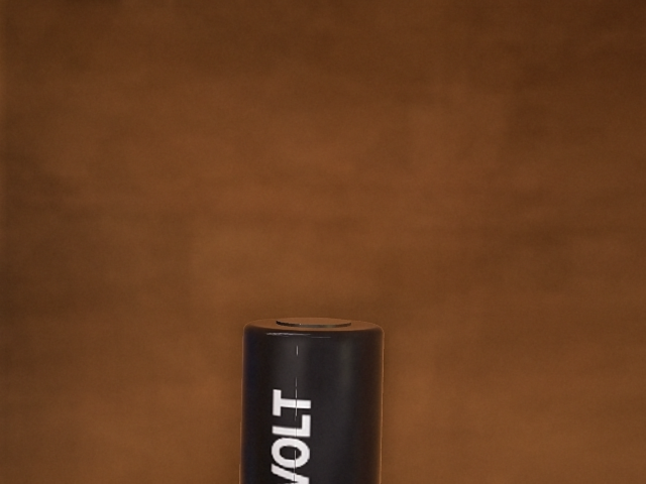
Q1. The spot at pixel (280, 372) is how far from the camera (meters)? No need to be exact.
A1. 0.07 m.

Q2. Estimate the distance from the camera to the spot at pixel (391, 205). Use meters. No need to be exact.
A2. 0.13 m.

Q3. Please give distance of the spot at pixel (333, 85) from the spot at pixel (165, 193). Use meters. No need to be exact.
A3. 0.03 m.

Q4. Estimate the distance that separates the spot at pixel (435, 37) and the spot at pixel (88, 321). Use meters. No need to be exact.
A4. 0.07 m.

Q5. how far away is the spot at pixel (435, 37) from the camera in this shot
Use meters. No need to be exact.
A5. 0.13 m.

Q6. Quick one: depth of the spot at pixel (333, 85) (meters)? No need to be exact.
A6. 0.13 m.

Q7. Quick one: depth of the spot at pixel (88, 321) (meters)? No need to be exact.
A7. 0.13 m.

